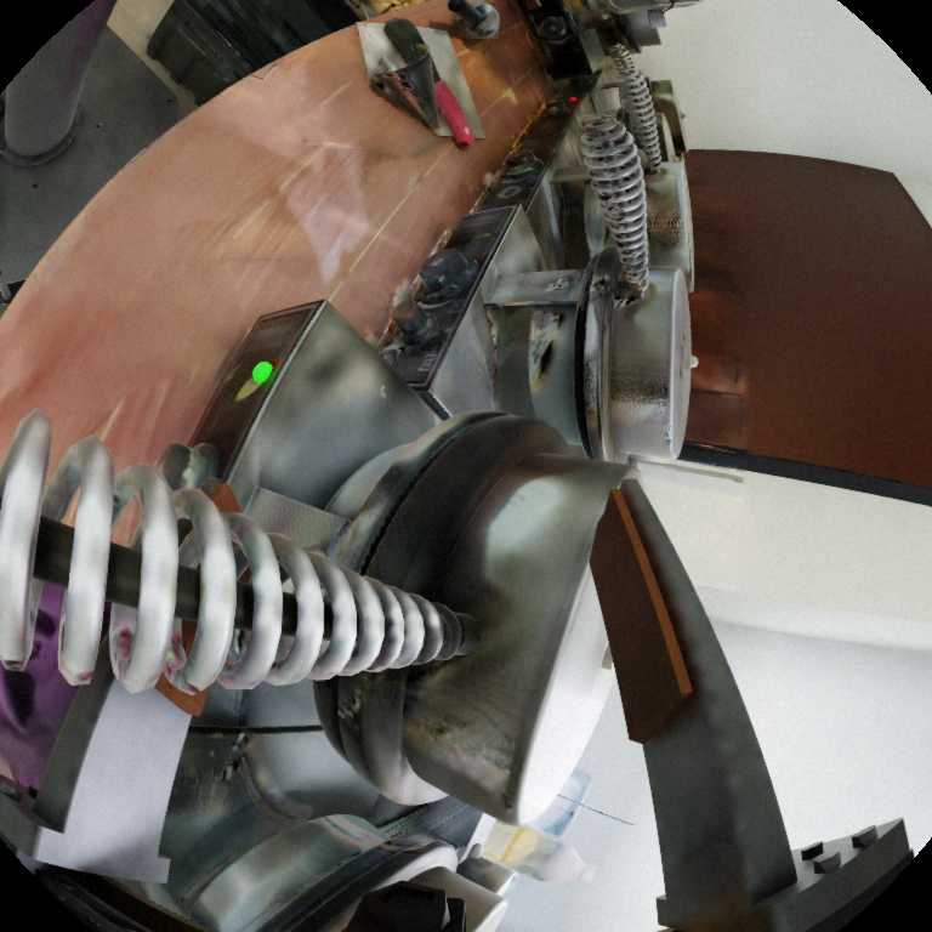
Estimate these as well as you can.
**Question:** In the approach direction, what's the distance between the fingertips and the point at (206, 262)?
(A) 20 centimeters (B) 29 centimeters
**Answer:** A

**Question:** How far do the fingertips need to slide left or right to match up with the point at (206, 262)?
(A) left: 17 centimeters (B) right: 17 centimeters
**Answer:** A

**Question:** which way to nudge the arm for the point at (678, 375), left or right
(A) left (B) right
**Answer:** B

